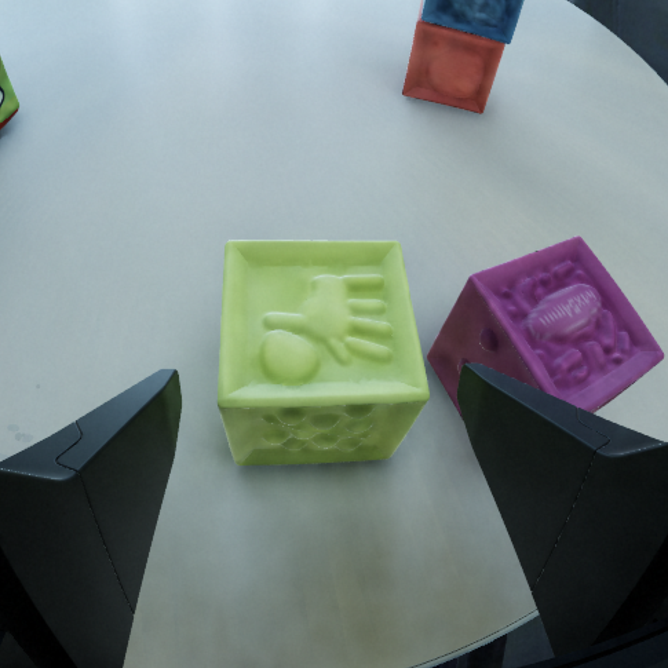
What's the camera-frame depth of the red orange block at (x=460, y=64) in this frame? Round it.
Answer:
10 inches.
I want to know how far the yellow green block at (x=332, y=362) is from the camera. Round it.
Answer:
5 inches.
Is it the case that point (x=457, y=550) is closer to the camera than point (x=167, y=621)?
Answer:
No.
